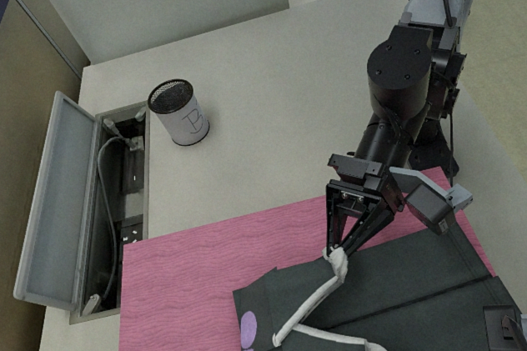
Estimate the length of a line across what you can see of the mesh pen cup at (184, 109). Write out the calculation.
True size ≈ 8.3 cm
Endpoints: (161, 122), (198, 103)
Size in pixels = √((198 - 161)² + (122 - 103)²) = 42 px
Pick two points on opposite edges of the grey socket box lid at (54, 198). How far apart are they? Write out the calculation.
True size ≈ 10.4 cm
Endpoints: (34, 194), (87, 206)
Size in pixels = √((87 - 34)² + (206 - 194)²) = 54 px
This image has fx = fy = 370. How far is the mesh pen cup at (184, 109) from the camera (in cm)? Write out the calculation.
Depth = focal length × true size / size in pixels = 370 × 8.3 / 42 = 73.1 cm
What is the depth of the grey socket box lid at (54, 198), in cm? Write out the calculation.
Depth = focal length × true size / size in pixels = 370 × 10.4 / 54 = 71.3 cm
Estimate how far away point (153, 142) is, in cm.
79.2
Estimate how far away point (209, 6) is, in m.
0.90
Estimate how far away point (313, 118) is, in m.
0.74
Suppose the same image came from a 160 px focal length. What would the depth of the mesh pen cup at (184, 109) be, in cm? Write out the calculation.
Depth = focal length × true size / size in pixels = 160 × 8.3 / 42 = 31.6 cm
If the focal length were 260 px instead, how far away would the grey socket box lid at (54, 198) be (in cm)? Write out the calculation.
Depth = focal length × true size / size in pixels = 260 × 10.4 / 54 = 50.1 cm
